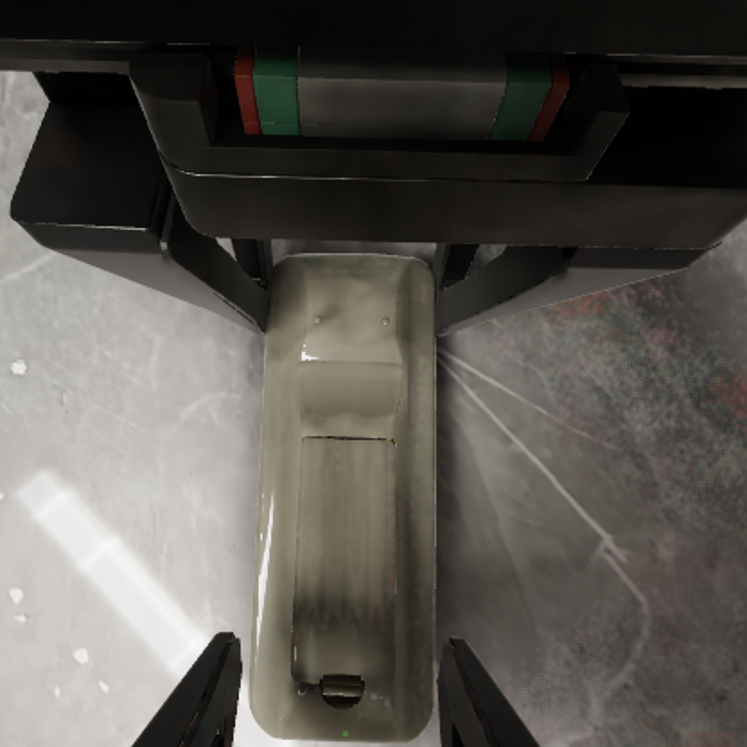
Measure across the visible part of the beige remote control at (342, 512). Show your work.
Physical size: about 12.6 cm
Endpoints: (340, 742), (345, 253)
Size in pixels = sqrt((345 - 340)^2 + (742 - 253)^2) = 489 px
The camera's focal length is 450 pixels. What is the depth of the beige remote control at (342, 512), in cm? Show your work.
Distance = focal length * physical size / size in pixels = 450 * 12.6 / 489 = 11.6 cm
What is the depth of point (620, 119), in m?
0.04
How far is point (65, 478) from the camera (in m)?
0.14
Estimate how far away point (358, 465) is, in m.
0.12
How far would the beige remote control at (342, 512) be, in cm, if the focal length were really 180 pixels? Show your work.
Distance = focal length * physical size / size in pixels = 180 * 12.6 / 489 = 4.6 cm
